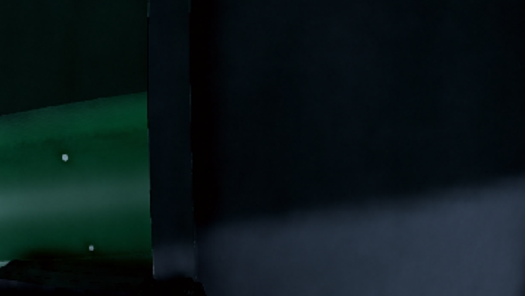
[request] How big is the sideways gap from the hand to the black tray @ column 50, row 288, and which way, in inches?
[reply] left: 3.5
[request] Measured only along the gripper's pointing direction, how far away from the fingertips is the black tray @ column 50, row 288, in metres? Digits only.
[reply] 0.057
